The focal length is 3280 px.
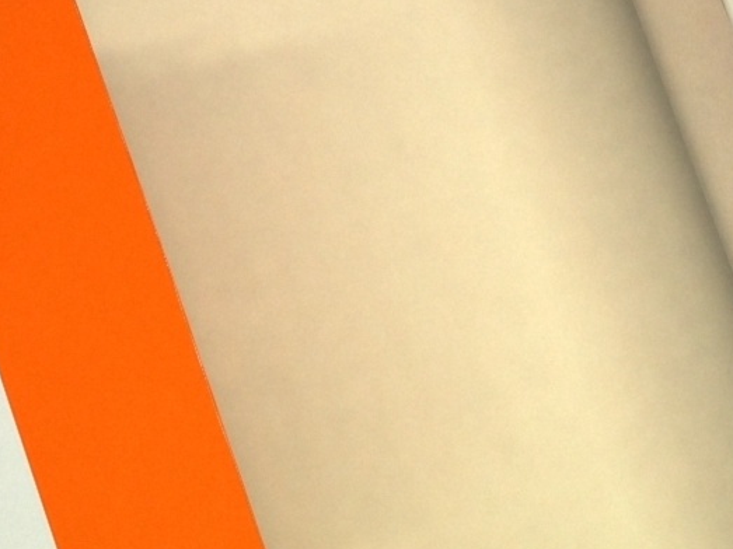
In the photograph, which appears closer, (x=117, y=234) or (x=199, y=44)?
(x=117, y=234)

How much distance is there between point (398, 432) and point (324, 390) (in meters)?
0.01

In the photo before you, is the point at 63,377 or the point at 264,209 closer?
the point at 63,377

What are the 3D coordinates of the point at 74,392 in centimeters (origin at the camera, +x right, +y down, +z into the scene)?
(-3.5, 1.4, 39.1)

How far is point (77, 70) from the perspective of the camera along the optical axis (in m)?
0.40

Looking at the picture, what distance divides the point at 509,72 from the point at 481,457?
0.06m

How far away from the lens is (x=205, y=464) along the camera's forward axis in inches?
15.35

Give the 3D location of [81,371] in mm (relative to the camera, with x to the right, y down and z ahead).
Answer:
(-34, 12, 392)

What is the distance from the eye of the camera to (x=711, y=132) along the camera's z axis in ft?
1.57

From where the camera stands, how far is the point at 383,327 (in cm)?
47.5

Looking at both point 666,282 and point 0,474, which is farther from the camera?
point 666,282

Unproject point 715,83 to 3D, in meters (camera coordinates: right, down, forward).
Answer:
(0.050, -0.028, 0.472)

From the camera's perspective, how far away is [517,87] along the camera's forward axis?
1.608 feet

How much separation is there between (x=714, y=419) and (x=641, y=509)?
18mm

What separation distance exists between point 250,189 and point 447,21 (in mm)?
41

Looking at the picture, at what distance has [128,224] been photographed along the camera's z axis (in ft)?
1.30

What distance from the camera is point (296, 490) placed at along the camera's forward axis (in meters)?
0.47

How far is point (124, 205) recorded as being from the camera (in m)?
0.40

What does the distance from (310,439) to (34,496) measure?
0.286 ft

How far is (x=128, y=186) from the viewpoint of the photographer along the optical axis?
0.40 m

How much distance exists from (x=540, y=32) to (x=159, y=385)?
0.12 meters
